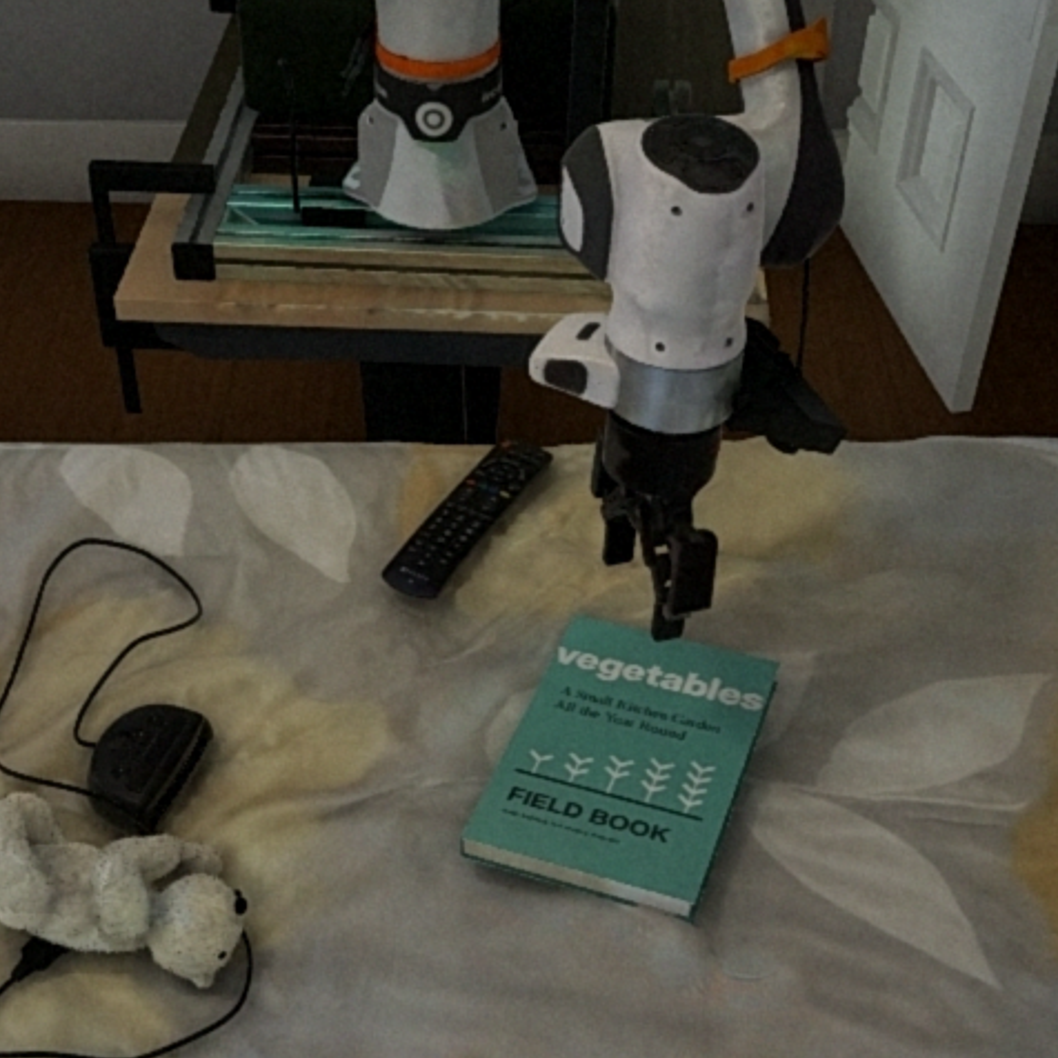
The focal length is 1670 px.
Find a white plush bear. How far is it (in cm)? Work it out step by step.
Location: (14, 836)
Edge pixels: (84, 952), (119, 838)
Span in the image = √((119 - 84)² + (952 - 838)²) = 119 px
Physical span ≈ 7.4 cm
Depth = focal length × physical span / span in the image = 1670 × 7.4 / 119 = 103.8 cm
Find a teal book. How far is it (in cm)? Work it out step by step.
Location: (583, 759)
Edge pixels: (518, 723), (735, 800)
Span in the image = √((735 - 518)² + (800 - 723)²) = 230 px
Physical span ≈ 16.3 cm
Depth = focal length × physical span / span in the image = 1670 × 16.3 / 230 = 118.4 cm
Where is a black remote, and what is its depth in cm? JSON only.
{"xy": [514, 458], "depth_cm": 142.5}
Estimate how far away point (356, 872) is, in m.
1.125
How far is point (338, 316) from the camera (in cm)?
159.1
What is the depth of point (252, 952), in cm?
109.4
